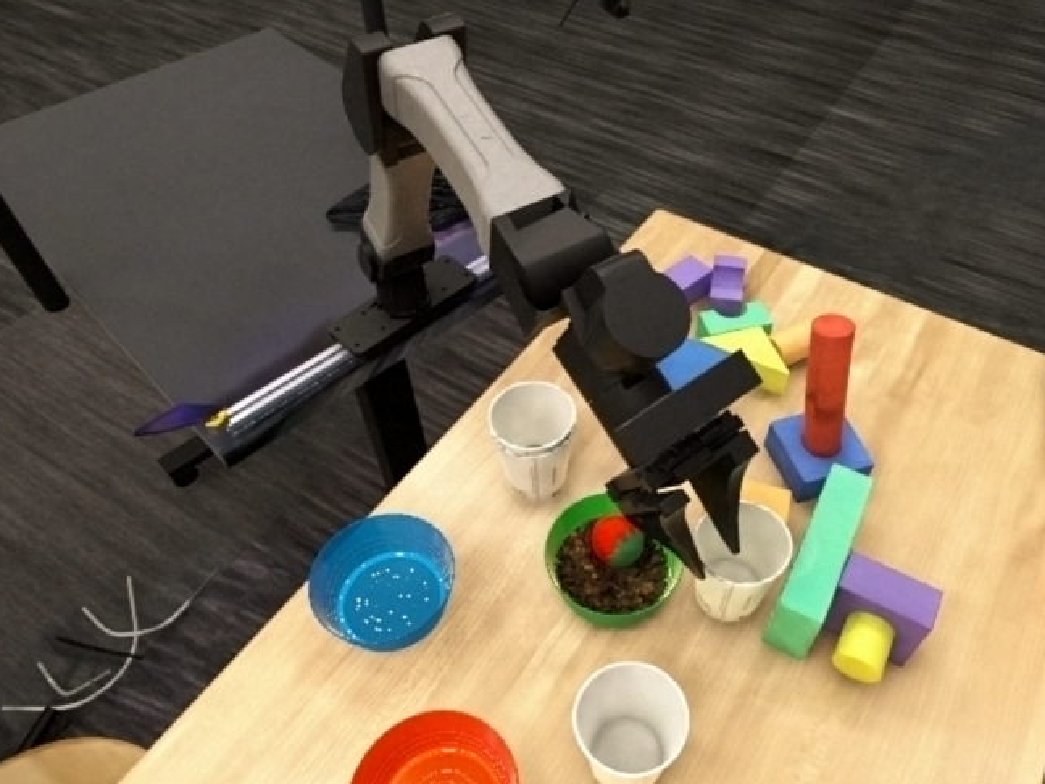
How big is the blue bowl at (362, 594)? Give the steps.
Real size ≈ 12.2 cm
Edge pixels: (359, 646), (403, 514)
Size in the image = √((403 - 359)² + (646 - 514)²) = 139 px
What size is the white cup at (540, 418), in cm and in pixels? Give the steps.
Real size ≈ 7.8 cm
Edge pixels: (489, 418), (575, 418)
Size in the image = 575 - 489 = 86 px
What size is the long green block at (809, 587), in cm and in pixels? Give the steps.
Real size ≈ 16.6 cm
Edge pixels: (783, 651), (857, 472)
Size in the image = √((857 - 783)² + (651 - 472)²) = 194 px
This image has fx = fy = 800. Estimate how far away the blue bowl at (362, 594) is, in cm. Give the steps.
Depth = focal length · real size / size in the image = 800 · 12.2 / 139 = 70.2 cm
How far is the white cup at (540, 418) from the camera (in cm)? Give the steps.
Depth = focal length · real size / size in the image = 800 · 7.8 / 86 = 72.6 cm
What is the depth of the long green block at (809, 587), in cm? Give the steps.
Depth = focal length · real size / size in the image = 800 · 16.6 / 194 = 68.5 cm
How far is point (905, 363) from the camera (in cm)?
89.2
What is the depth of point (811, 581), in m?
0.63
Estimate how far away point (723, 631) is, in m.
0.69
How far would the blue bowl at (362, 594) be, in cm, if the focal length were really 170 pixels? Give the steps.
Depth = focal length · real size / size in the image = 170 · 12.2 / 139 = 14.9 cm
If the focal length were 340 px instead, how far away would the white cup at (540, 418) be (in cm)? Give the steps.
Depth = focal length · real size / size in the image = 340 · 7.8 / 86 = 30.8 cm
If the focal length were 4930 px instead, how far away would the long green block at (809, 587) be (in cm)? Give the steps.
Depth = focal length · real size / size in the image = 4930 · 16.6 / 194 = 421.8 cm
